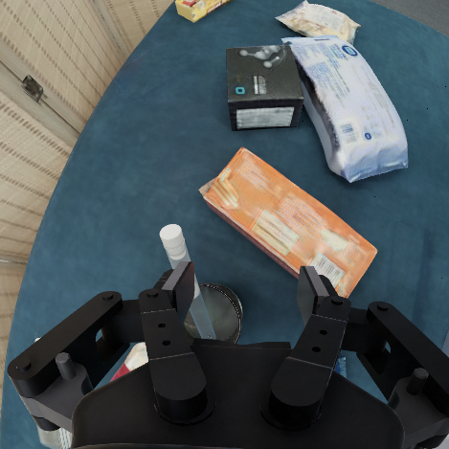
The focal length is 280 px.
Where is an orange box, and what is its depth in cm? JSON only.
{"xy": [258, 200], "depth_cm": 34.8}
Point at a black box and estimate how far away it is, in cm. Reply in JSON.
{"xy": [258, 76], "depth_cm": 35.1}
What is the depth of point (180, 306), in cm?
12.4
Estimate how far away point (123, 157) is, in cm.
42.0
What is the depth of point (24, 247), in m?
0.633
